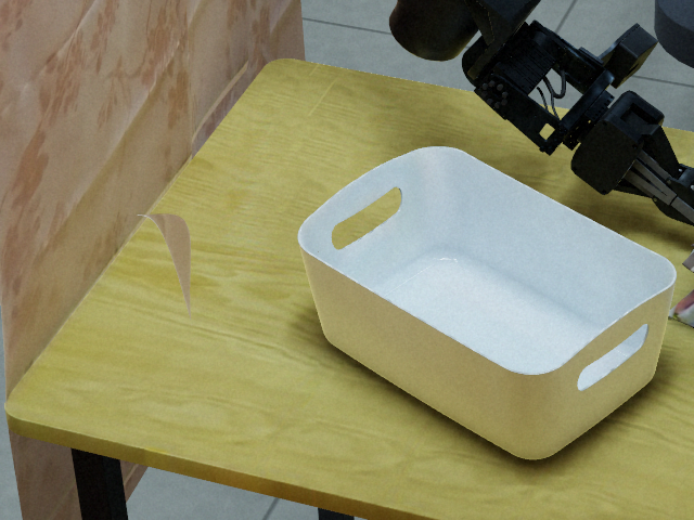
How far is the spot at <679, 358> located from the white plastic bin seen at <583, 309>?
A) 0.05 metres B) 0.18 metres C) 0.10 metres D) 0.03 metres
C
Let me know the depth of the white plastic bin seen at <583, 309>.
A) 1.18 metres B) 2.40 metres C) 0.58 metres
B
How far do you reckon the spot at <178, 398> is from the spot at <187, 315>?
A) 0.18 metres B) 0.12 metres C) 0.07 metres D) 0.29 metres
B
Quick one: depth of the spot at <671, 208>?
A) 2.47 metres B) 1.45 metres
A
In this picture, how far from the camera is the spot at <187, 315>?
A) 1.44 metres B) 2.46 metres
B
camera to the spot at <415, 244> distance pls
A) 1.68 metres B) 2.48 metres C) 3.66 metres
B
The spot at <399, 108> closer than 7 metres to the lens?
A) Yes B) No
A
